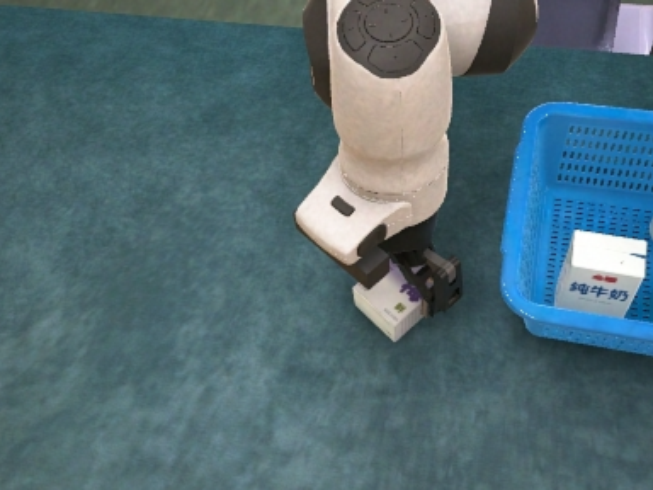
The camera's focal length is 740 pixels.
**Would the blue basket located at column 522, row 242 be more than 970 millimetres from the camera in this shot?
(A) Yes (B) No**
B

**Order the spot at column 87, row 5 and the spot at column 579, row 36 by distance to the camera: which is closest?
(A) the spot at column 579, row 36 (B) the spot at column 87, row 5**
A

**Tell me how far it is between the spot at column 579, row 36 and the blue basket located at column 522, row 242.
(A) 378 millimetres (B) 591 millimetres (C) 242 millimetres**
B

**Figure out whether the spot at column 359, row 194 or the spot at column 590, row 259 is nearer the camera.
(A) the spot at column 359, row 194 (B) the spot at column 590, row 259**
A

